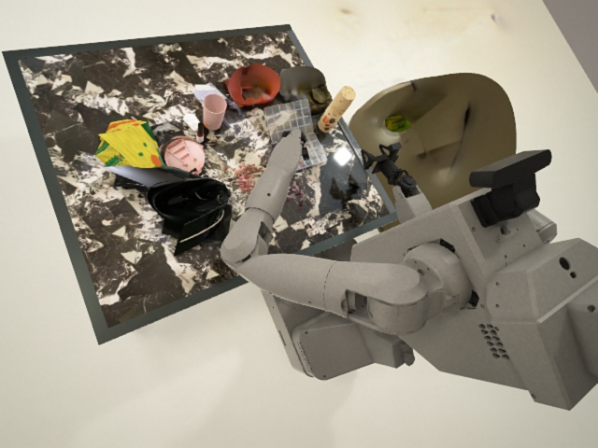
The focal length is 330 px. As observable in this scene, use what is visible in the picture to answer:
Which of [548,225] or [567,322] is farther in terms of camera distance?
[548,225]

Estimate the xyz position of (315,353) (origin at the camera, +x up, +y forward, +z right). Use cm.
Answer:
(-51.3, 129.4, 6.5)

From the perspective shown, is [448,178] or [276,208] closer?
[276,208]

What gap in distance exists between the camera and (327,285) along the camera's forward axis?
687mm

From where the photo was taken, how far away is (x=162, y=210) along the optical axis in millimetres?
1110

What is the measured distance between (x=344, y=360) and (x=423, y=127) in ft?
5.424

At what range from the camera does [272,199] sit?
36.60 inches

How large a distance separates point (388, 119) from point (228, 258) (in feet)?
5.145

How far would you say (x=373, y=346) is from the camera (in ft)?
3.947

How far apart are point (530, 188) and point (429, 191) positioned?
4.958ft

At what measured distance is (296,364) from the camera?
1454 millimetres

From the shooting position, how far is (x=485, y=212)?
2.075 ft

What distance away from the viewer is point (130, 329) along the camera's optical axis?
99.9cm

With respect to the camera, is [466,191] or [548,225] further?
[466,191]

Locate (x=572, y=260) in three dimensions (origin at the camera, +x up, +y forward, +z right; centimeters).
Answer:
(-6.5, 57.7, 48.4)

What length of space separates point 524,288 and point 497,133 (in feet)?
7.059

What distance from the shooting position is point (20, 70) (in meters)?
1.097
